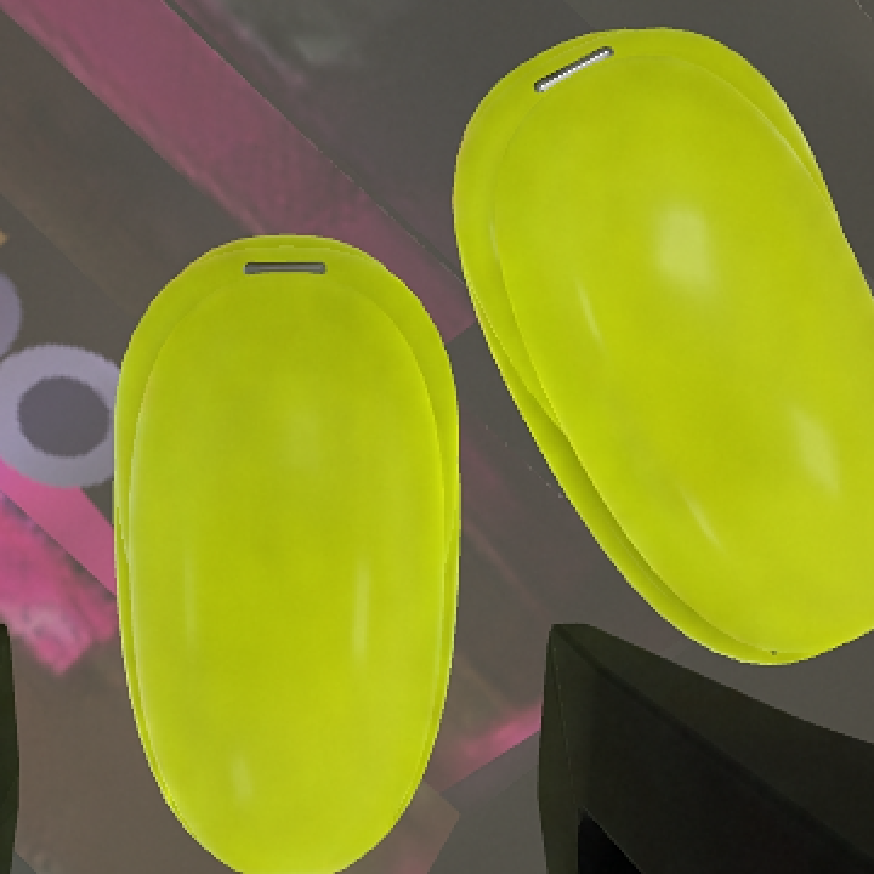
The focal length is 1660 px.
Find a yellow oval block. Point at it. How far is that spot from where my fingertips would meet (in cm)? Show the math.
Where the fingertips would meet: pixel (279, 703), depth ≈ 11.8 cm
Yellow oval block: pixel (258, 574), depth ≈ 13.2 cm
Forward = object depth - fingertip depth = 13.2 - 11.8 = 1.4 cm
Right of the fingertips ≈ -0.2 cm
Down from the fingertips ≈ -0.8 cm
Total distance = sqrt(forward^2 + right^2 + down^2) = sqrt(1.4^2 + (-0.2)^2 + (-0.8)^2) = 1.6 cm
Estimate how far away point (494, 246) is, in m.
0.136
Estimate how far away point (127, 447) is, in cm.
14.1
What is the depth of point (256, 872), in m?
0.142
